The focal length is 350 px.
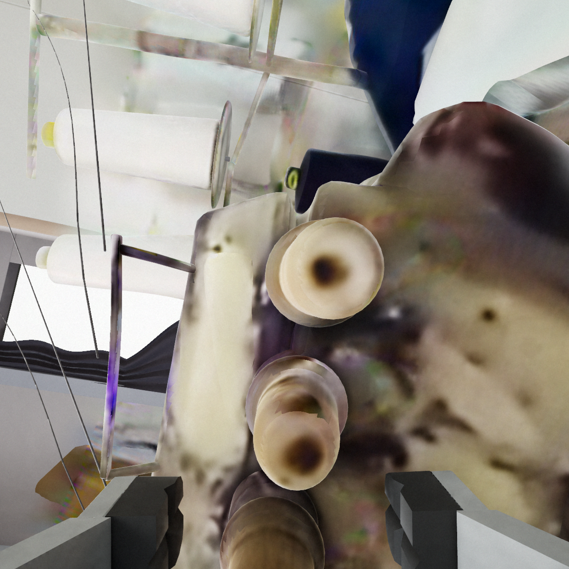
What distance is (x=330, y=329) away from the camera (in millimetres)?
104

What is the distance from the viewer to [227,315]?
0.376ft

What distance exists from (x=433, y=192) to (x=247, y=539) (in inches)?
4.04

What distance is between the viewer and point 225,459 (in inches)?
4.50

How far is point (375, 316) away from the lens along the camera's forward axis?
0.337 ft

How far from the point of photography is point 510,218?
0.097 meters

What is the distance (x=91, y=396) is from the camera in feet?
5.446

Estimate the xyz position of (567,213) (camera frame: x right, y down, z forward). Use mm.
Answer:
(83, -21, 102)

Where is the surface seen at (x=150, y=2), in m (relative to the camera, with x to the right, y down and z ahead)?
(-0.134, -0.281, 0.351)

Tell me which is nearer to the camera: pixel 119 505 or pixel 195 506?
pixel 119 505

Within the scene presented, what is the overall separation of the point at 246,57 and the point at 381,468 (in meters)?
0.456

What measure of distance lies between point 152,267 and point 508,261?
39.2cm

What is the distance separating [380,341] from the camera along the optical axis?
10.3cm

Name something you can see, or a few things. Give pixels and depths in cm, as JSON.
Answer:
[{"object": "machine tension knob", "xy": [289, 384], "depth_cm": 8.2}, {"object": "thread stand", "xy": [138, 42], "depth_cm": 40.0}]

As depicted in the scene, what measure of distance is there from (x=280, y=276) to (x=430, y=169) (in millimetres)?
54

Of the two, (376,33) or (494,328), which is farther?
(376,33)

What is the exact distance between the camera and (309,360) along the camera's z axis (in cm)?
9.6

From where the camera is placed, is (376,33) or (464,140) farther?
(376,33)
